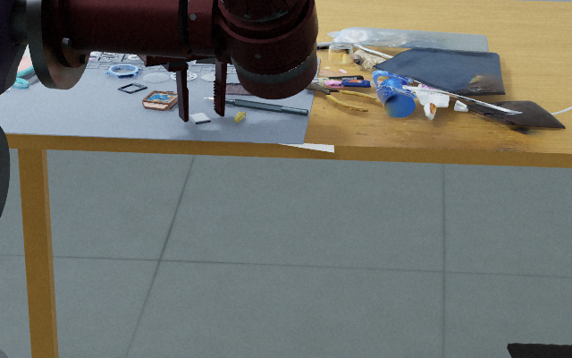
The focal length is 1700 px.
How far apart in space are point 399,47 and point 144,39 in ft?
2.639

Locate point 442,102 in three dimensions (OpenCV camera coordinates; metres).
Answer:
(0.206, -0.100, 2.223)

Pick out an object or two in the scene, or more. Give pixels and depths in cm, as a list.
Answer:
- precision screwdriver [289, 111]: 223.1 cm
- blue cylinder [403, 99]: 222.3 cm

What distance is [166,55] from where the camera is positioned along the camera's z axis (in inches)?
66.01

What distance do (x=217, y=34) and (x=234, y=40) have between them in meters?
0.028

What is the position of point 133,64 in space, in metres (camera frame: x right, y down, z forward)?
(-0.216, -0.162, 2.408)

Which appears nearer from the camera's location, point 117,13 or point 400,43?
point 117,13

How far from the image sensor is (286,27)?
162.0 centimetres

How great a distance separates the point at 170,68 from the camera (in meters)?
2.136

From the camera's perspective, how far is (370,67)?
7.830 ft

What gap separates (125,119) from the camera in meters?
2.219

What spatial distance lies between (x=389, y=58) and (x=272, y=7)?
811 millimetres

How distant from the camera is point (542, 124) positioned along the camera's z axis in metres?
2.196

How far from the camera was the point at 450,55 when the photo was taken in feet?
7.804

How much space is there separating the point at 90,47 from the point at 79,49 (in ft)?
0.061

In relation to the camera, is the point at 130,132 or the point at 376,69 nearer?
the point at 130,132

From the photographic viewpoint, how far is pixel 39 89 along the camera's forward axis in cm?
232.1

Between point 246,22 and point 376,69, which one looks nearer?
point 246,22
